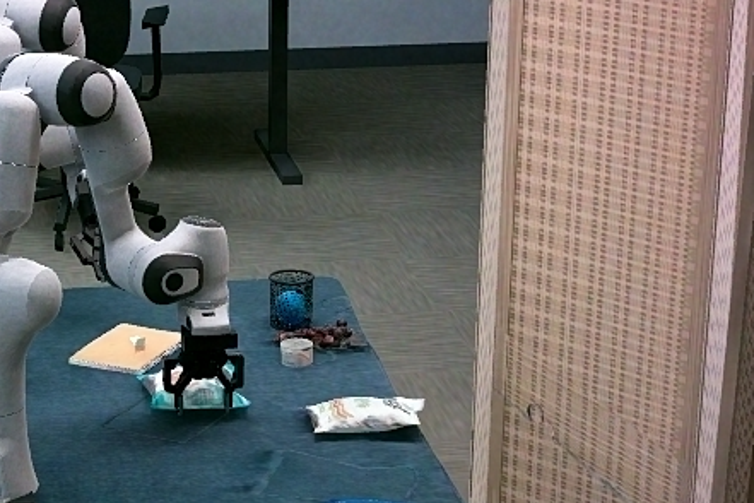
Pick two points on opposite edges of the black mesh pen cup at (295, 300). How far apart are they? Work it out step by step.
Physical span ≈ 7.9 cm
Edges: (270, 300), (312, 300)
Apparent span = 312 − 270 = 42 px
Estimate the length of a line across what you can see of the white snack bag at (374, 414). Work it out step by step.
Physical span ≈ 18.4 cm
Edges: (309, 414), (417, 414)
Apparent span = 417 − 309 = 108 px
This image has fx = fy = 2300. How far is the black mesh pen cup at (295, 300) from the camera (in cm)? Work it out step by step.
Distance from the camera = focal length × physical span / apparent span = 2300 × 7.9 / 42 = 432.6 cm
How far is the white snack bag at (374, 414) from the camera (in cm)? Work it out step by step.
Distance from the camera = focal length × physical span / apparent span = 2300 × 18.4 / 108 = 391.9 cm
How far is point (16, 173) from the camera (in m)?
3.48
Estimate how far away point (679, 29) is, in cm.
417.0
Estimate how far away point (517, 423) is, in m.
4.72
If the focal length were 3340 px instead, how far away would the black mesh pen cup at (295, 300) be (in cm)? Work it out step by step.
Distance from the camera = focal length × physical span / apparent span = 3340 × 7.9 / 42 = 628.2 cm
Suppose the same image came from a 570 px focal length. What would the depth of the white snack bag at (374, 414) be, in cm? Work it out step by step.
Distance from the camera = focal length × physical span / apparent span = 570 × 18.4 / 108 = 97.1 cm
